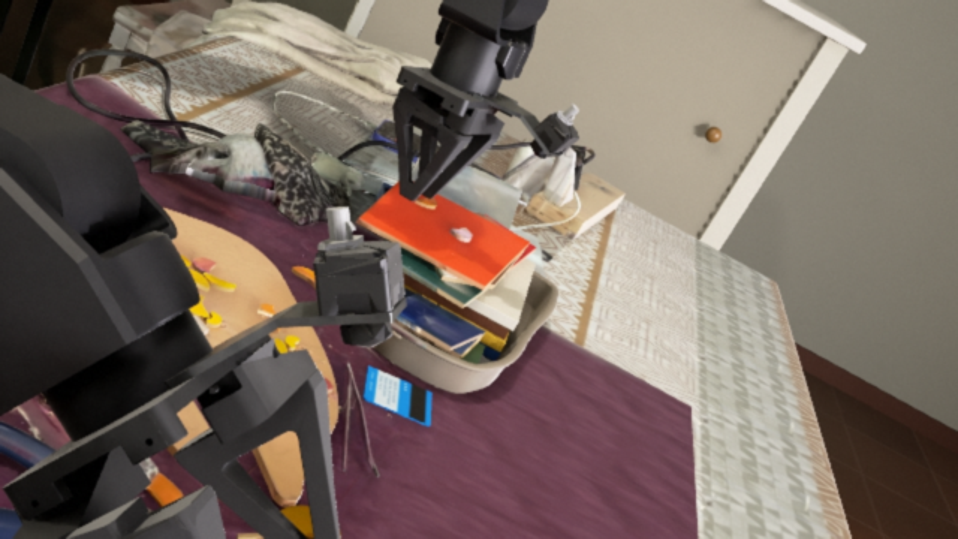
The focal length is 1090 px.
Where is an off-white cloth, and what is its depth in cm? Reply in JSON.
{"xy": [325, 51], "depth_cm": 144.2}
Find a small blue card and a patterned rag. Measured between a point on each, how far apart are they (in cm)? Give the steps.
Small blue card: at (388, 385), depth ≈ 82.0 cm
Patterned rag: at (258, 156), depth ≈ 99.5 cm
Difference across the image ≈ 23.3 cm
Depth difference = 99.5 - 82.0 = 17.5 cm
Distance = √(difference across the image² + depth difference²) = √(23.3² + 17.5²) = 29.1 cm
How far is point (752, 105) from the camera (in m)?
2.19
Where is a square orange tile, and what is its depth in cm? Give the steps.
Position in the image: (415, 223)
Edges: (378, 200), (507, 266)
Size in the image = √((507 - 378)² + (266 - 200)²) = 145 px
True size ≈ 12.7 cm
Depth = focal length × true size / size in the image = 1090 × 12.7 / 145 = 95.5 cm
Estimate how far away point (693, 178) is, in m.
2.26
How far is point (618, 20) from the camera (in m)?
2.18
